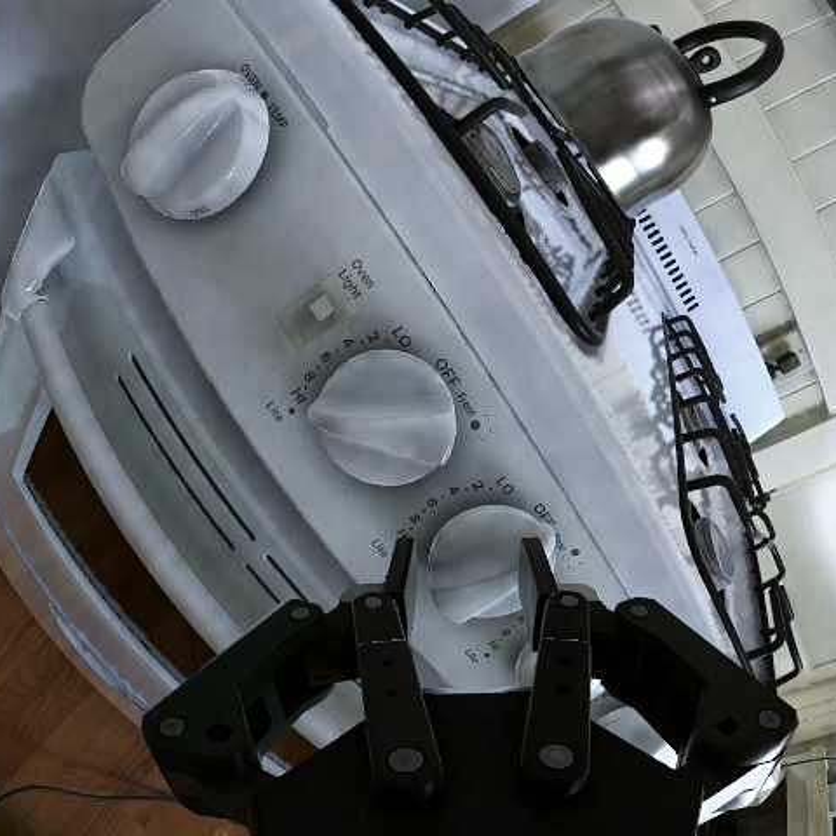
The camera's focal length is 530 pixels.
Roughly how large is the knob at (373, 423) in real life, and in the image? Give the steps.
Actual span: about 5.1 cm
Endpoints: (324, 448), (447, 387)
Span in the image = sqrt((447 - 324)^2 + (448 - 387)^2) = 137 px
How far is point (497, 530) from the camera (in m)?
0.197
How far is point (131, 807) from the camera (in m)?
0.604
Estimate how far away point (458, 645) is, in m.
0.227
